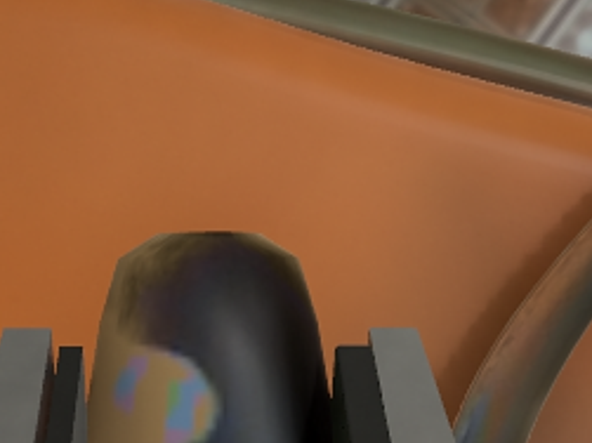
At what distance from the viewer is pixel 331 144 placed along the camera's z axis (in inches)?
6.76

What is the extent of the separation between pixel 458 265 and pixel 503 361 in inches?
0.70

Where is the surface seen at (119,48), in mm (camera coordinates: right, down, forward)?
(-24, -23, 173)

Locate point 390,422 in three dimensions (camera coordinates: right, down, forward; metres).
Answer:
(0.007, 0.016, 0.101)

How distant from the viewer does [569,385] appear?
0.170m

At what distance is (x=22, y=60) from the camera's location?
0.173m

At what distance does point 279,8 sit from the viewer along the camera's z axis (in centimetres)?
19.7

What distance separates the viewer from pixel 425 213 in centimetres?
17.1

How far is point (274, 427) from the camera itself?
0.108m

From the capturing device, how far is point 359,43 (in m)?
0.196

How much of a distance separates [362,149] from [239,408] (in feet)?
0.229

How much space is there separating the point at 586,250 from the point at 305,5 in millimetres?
64

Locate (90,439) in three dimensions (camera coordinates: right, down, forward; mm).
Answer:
(-18, 19, 112)

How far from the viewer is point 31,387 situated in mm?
103

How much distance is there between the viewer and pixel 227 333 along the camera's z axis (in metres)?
0.109

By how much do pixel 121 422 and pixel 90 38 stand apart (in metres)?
0.077

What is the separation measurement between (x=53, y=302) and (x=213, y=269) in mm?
67
